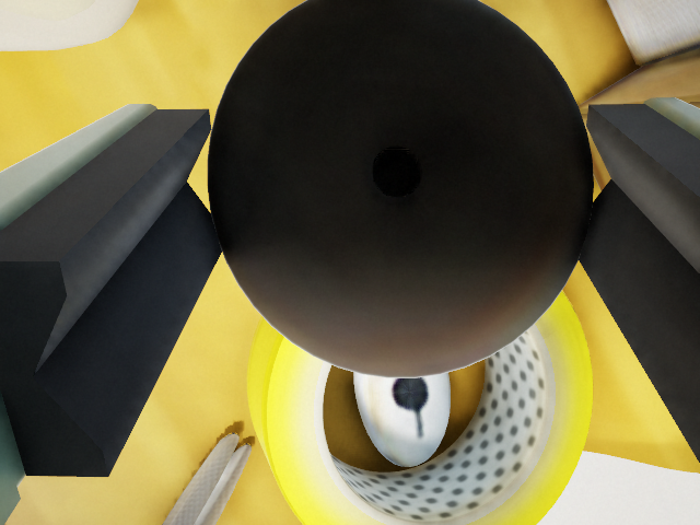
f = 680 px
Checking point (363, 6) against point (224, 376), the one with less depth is point (363, 6).
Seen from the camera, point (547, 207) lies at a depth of 9.5 centimeters.
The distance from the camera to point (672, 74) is 24.6 centimeters.
